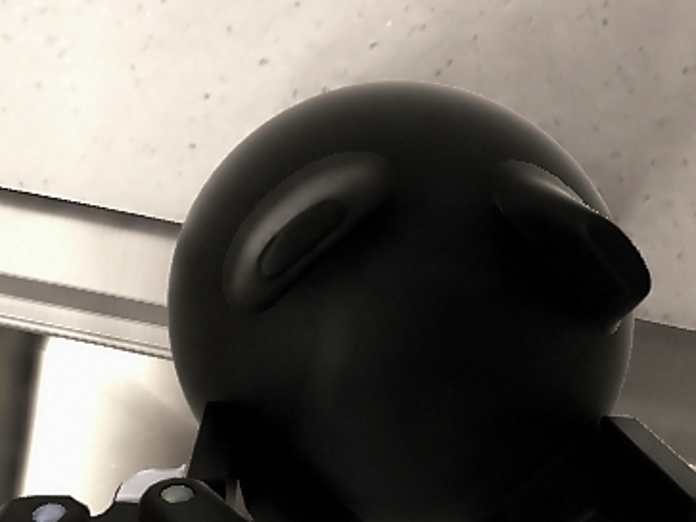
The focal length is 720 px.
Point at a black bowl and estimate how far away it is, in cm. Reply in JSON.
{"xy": [455, 377], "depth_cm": 14.1}
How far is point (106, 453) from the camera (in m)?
0.40
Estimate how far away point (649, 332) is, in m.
0.25
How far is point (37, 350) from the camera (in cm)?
38.6
